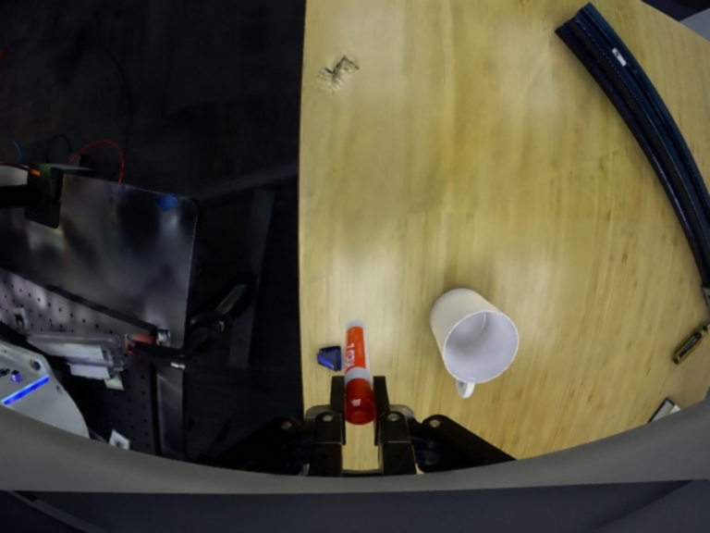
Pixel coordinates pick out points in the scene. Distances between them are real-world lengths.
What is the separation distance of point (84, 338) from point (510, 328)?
0.493m

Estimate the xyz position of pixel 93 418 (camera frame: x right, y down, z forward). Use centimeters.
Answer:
(-40.0, 23.3, 39.3)

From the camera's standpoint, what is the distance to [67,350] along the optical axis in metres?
0.322

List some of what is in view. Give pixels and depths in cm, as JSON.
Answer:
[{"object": "black rail", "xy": [605, 44], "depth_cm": 25.6}, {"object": "black blue wedge", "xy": [335, 364], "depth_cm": 37.4}, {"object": "white cup", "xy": [471, 345], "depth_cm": 36.0}]

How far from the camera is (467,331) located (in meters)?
0.362

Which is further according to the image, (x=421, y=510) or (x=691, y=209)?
(x=691, y=209)

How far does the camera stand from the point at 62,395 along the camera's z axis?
305mm

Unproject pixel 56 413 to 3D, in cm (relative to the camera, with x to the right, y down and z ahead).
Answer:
(-36.2, 17.8, 28.6)

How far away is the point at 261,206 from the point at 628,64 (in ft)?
3.126

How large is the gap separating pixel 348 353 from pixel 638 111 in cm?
40.7

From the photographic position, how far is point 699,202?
0.289 meters

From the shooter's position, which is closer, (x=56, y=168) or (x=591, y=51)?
(x=591, y=51)

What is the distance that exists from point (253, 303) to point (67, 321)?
0.717m

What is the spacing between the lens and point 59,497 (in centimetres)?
1.7

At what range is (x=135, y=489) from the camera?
0.012 m

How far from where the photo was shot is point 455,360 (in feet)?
1.102

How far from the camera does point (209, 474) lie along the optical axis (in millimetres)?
15

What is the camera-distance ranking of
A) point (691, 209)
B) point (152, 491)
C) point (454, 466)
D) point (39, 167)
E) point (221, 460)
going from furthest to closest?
point (39, 167)
point (691, 209)
point (454, 466)
point (221, 460)
point (152, 491)
